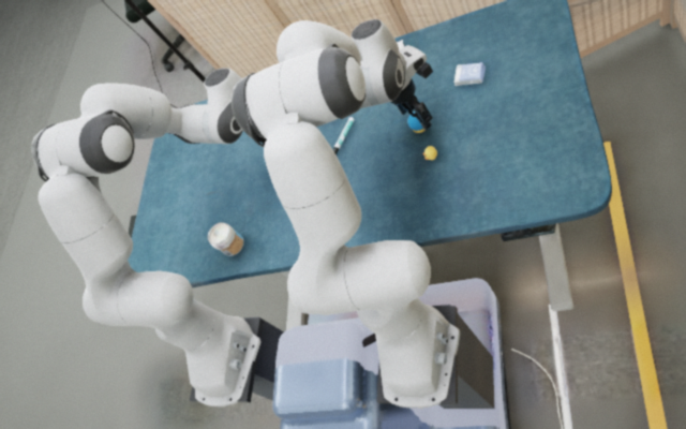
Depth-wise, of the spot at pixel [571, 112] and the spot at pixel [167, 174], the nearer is the spot at pixel [571, 112].
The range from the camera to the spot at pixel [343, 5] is 8 ft.
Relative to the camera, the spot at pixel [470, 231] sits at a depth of 4 ft.
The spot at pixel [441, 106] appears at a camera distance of 5 ft.
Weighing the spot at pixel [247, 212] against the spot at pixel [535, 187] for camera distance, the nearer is the spot at pixel [535, 187].
